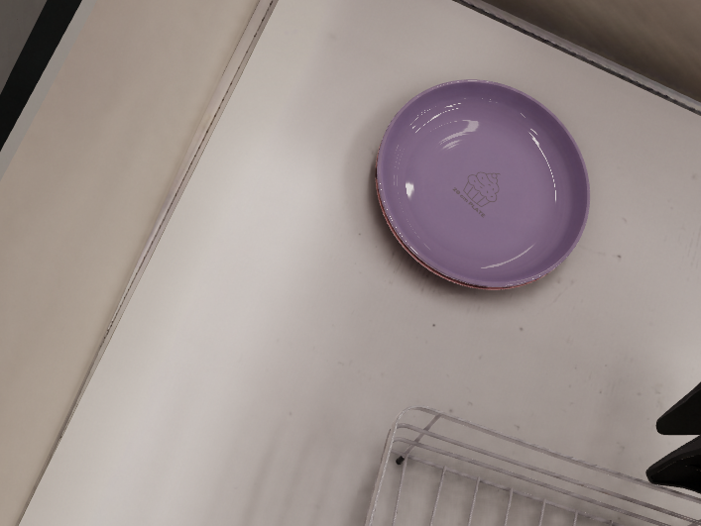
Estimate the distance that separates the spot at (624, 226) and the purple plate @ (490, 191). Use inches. 5.4in
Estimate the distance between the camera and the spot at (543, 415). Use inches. 39.9in
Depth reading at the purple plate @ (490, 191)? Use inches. 41.4in
